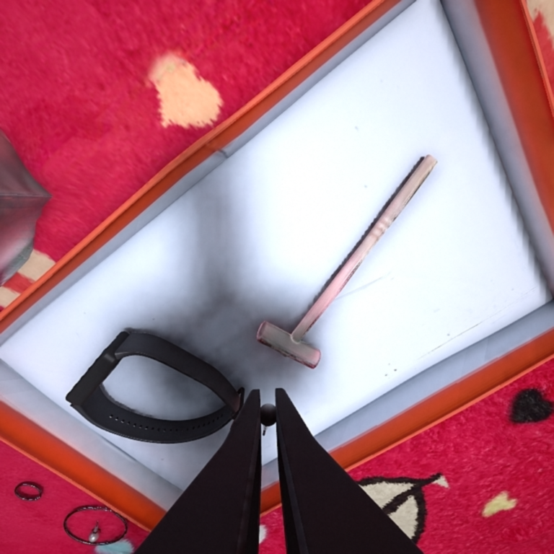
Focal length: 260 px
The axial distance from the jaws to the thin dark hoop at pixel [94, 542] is 63 mm.
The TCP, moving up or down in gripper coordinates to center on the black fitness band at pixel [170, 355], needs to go 12 mm down.
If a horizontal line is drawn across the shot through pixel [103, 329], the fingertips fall below it.
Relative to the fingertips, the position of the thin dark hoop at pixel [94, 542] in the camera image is lower.
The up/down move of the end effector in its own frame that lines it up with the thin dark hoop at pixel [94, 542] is 210 mm down.
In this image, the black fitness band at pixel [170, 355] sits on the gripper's left.
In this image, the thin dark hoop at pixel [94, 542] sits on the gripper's left.
